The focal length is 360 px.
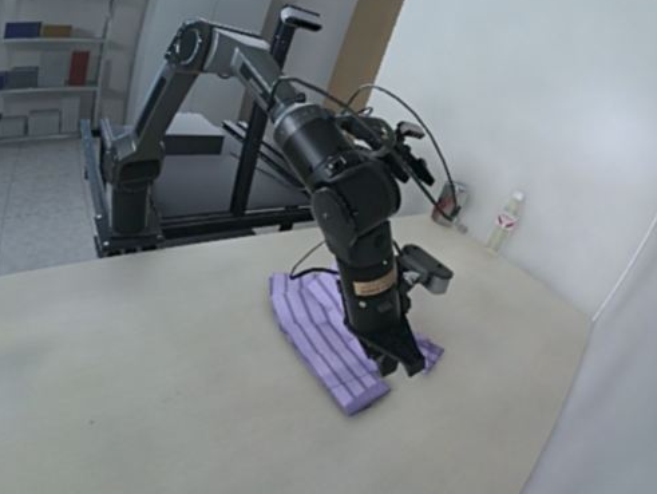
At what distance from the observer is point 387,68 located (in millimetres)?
1347

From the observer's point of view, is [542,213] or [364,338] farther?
[542,213]

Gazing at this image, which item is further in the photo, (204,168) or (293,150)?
(204,168)

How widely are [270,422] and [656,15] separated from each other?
1394 mm

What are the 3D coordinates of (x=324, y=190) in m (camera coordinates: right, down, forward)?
(-0.003, -0.046, 0.288)

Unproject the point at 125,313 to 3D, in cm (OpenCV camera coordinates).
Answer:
(-30.5, 9.8, 46.6)

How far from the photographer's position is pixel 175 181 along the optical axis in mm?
884

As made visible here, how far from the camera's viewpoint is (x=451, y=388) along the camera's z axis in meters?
0.522

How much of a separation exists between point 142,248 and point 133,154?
0.198 metres

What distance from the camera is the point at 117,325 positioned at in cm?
44.2

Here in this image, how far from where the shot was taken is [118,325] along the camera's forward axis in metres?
0.443

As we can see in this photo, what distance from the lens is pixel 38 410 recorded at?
287mm

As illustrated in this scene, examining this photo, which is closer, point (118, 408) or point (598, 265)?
point (118, 408)

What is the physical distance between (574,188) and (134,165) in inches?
44.83

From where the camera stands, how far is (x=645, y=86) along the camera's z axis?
66.4 centimetres

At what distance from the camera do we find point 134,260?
1.884 ft

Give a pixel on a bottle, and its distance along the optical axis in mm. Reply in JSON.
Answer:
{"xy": [505, 229], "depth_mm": 1041}

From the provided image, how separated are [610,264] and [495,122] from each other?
1.976 feet
